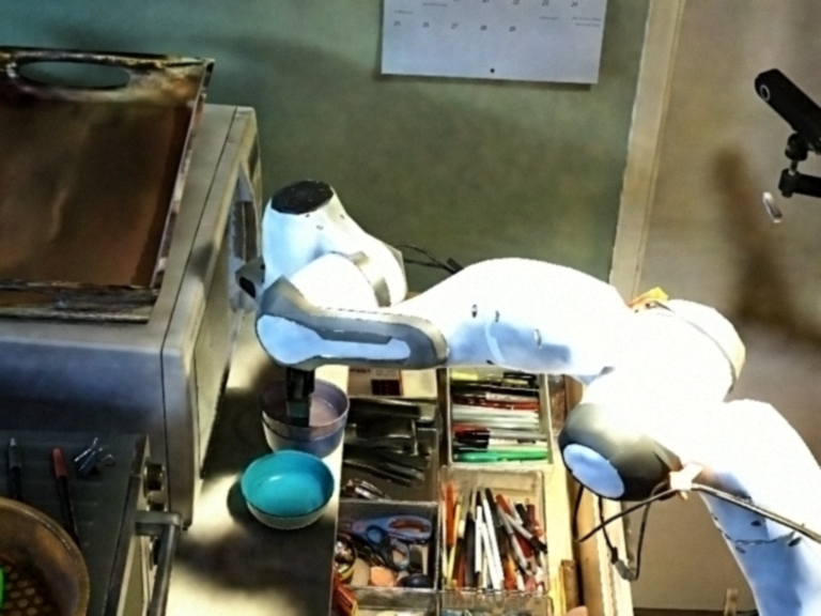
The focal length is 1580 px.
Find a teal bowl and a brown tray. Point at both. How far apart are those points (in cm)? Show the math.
Teal bowl: pixel (290, 480), depth ~ 200.9 cm
Brown tray: pixel (103, 225), depth ~ 190.9 cm
Offset across the image ~ 38.8 cm
Depth offset = 200.9 - 190.9 = 10.0 cm
Total distance = sqrt(offset across the image**2 + depth offset**2) = sqrt(38.8**2 + 10.0**2) = 40.1 cm
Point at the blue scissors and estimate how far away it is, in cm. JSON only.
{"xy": [388, 523], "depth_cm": 220.8}
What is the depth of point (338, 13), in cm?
218.6
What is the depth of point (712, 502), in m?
1.46
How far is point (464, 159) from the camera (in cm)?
233.7
